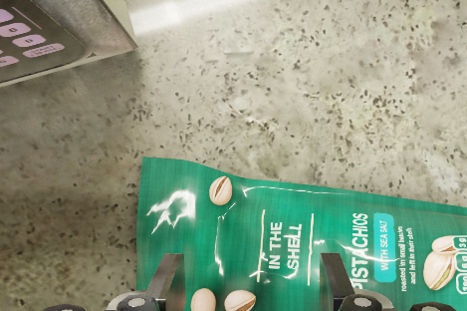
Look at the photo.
- Teleop check — nudging the hand 40mm forward, would it still be short of pixel (x=381, y=235)?
- Yes.
- Pixel (x=381, y=235), left of the hand or right of it?
- Right.
- Which horizontal and vertical shift centers the end effector on pixel (x=437, y=284), in mm?
- 95mm to the right, then 31mm down.
